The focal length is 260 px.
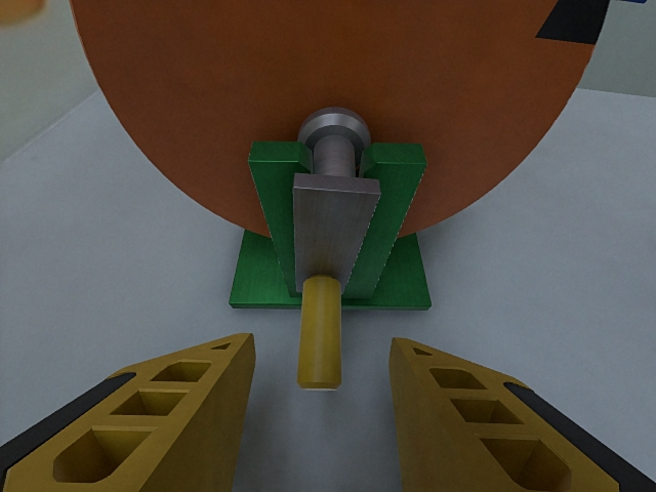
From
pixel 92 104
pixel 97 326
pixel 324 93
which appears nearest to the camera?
pixel 324 93

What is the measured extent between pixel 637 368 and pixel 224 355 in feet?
0.649

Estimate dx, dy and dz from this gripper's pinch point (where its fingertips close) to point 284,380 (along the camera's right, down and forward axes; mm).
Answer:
(-20, 31, 35)

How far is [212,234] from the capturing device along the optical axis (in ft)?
0.567

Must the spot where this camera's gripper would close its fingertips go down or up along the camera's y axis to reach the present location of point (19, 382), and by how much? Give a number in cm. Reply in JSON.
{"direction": "down", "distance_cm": 3.1}

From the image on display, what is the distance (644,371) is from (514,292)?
0.066m

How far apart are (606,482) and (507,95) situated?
8.1cm

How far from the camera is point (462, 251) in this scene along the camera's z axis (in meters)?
0.168

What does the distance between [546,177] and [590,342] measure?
12.8cm

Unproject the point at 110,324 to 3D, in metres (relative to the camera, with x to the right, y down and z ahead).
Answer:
(-0.118, 0.042, 0.141)

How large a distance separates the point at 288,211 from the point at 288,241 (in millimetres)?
17

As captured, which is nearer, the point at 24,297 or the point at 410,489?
the point at 410,489

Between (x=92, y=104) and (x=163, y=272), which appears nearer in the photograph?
(x=163, y=272)

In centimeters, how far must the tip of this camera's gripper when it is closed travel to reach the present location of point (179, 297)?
10.1

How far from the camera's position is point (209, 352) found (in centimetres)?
7.3

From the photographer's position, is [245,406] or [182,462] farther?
[245,406]

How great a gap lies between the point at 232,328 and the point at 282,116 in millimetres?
112

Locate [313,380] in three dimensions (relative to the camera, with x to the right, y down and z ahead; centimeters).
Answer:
(-0.4, 3.9, 7.5)

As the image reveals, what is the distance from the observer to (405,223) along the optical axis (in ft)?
0.386

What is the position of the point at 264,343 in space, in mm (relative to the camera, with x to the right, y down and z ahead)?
(-33, 51, 137)

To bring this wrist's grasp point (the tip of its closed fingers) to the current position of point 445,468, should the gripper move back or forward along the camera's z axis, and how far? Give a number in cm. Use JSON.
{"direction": "back", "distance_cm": 4.6}

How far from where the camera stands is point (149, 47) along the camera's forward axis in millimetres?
61

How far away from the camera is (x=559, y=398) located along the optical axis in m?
0.125

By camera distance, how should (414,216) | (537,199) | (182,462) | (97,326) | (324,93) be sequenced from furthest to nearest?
(537,199) > (97,326) > (414,216) > (324,93) > (182,462)

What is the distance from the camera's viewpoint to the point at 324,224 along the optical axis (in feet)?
0.227

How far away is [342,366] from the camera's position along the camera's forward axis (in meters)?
0.131

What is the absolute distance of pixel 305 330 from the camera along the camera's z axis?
0.275 feet
